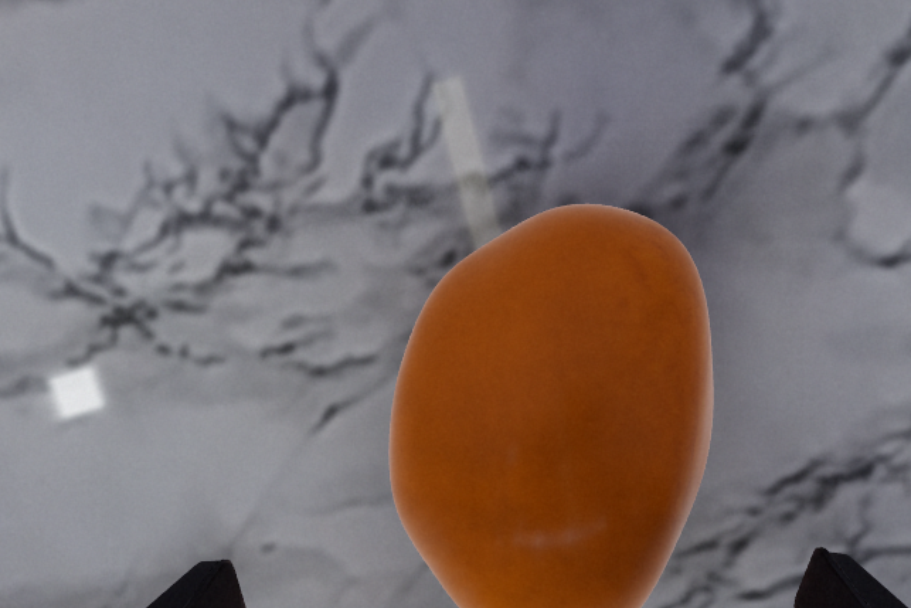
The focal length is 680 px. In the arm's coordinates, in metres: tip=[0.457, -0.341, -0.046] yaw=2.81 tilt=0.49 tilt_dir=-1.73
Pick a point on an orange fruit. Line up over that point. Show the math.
Orange fruit: at (502, 472)
Where the gripper would land: (511, 580)
Gap right in the picture ≈ -0.001 m
Gap up in the picture ≈ 0.018 m
Picture right, in the arm's axes = (cos(yaw), sin(yaw)) = (cos(2.81), sin(2.81)) = (-0.946, 0.326)
Picture up, in the arm's axes = (-sin(yaw), cos(yaw)) = (-0.326, -0.946)
Move = gap right × picture right + gap up × picture up = -0.001 × (-0.946, 0.326) + 0.018 × (-0.326, -0.946) = (-0.005, -0.017) m
New position = tip + move = (0.457, -0.341) + (-0.005, -0.017) = (0.452, -0.358) m
Length of the move = √((-0.005)² + (-0.017)²) = 0.018 m
Lined up already (within 0.02 m)? 0.018 < 0.02, so yes
